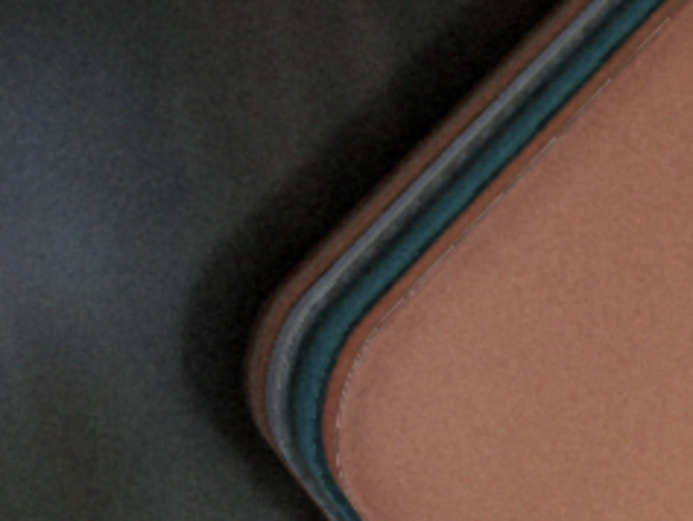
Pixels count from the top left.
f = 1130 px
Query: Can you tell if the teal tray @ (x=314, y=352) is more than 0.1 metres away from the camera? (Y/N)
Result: Y
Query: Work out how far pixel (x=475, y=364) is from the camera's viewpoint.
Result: The camera is separated from pixel (x=475, y=364) by 0.261 metres.
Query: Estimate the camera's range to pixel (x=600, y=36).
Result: In camera coordinates, pixel (x=600, y=36) has a depth of 0.266 metres.
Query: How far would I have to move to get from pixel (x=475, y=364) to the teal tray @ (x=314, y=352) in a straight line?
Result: The 3D distance between pixel (x=475, y=364) and the teal tray @ (x=314, y=352) comes to 0.045 metres.
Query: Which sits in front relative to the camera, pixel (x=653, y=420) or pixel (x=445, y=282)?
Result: Measured from the camera, the closer of pixel (x=653, y=420) and pixel (x=445, y=282) is pixel (x=445, y=282).
